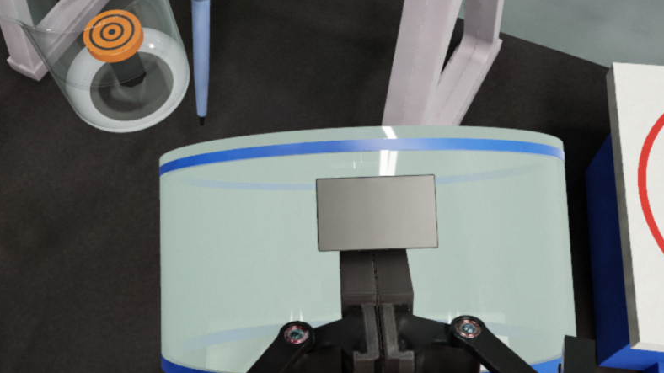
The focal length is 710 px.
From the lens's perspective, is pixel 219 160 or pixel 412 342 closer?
pixel 412 342

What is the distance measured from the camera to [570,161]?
466mm

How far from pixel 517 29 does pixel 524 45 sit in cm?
45.0

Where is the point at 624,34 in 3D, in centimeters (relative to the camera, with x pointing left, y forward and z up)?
(-35.3, 86.4, 18.3)

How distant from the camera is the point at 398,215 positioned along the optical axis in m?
0.154

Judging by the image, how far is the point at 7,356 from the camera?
16.29 inches

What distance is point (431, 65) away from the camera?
1.068 ft

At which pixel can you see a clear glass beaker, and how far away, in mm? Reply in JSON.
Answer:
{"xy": [92, 19], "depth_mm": 455}

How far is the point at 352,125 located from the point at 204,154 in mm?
285

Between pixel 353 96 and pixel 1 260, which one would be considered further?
pixel 353 96

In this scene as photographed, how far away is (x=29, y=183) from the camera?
18.32 inches

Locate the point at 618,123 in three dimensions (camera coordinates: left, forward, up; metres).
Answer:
(-0.145, 0.364, 0.032)

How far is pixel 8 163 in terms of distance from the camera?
47.2 centimetres

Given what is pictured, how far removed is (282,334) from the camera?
0.486ft

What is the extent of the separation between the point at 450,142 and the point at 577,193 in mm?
294

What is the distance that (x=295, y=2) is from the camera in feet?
1.741

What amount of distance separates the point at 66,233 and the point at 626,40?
0.707m

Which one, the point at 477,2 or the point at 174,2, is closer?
the point at 477,2
